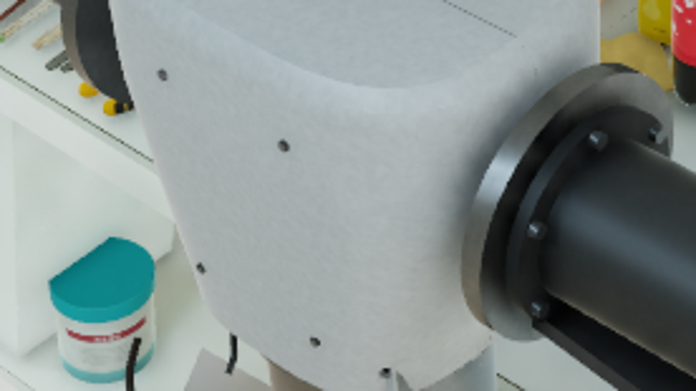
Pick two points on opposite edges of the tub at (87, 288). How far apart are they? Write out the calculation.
True span: about 15.2 cm
Opposite edges: (102, 242), (102, 382)
Span in the image = 382 - 242 = 140 px
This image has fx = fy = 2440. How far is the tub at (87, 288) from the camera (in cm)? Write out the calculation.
Distance = focal length * true span / span in the image = 2440 * 15.2 / 140 = 264.9 cm
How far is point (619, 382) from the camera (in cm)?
140.6
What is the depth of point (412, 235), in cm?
142.6
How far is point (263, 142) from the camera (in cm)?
144.1
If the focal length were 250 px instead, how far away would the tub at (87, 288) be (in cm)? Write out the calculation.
Distance = focal length * true span / span in the image = 250 * 15.2 / 140 = 27.1 cm
